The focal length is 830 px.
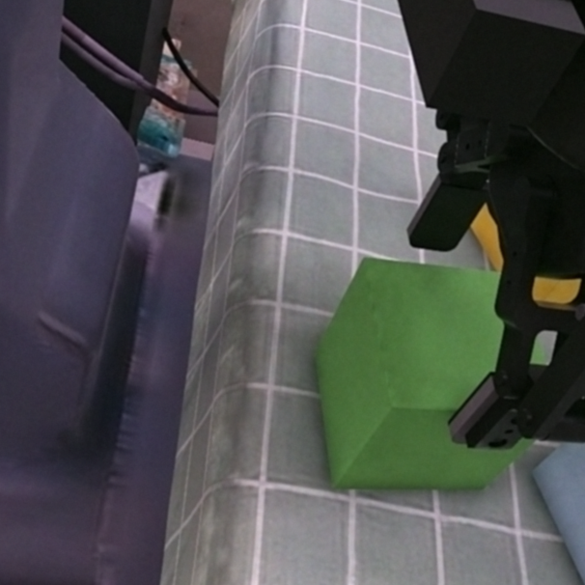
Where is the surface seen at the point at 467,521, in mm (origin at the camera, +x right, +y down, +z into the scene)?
(75, 99, 358)

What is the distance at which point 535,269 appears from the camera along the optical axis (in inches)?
9.80

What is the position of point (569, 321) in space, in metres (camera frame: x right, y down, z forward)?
(0.085, 0.009, 0.255)

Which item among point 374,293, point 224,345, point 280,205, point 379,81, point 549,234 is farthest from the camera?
point 379,81

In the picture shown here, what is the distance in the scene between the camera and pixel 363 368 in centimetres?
32.8

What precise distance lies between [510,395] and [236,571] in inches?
5.21

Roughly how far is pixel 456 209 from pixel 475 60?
16.9 cm

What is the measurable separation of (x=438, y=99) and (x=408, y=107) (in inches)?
14.32

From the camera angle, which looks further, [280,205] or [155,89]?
[155,89]

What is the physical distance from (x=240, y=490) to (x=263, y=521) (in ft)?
0.054

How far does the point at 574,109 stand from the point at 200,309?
314 mm

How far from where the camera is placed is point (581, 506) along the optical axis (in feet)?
1.157

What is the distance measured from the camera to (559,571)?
1.168 feet

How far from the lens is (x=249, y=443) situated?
35.6 centimetres

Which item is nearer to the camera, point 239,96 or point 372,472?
point 372,472

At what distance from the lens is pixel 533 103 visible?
179 mm

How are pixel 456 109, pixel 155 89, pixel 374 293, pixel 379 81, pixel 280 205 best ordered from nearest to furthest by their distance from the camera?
pixel 456 109 → pixel 374 293 → pixel 280 205 → pixel 379 81 → pixel 155 89

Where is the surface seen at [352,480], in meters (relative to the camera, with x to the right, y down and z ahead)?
(0.025, 0.077, 0.344)

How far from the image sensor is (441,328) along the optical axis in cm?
32.7

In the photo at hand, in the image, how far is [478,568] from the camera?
346 millimetres

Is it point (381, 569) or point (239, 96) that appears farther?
point (239, 96)

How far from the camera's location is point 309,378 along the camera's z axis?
0.381 m

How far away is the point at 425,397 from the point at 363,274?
60 mm
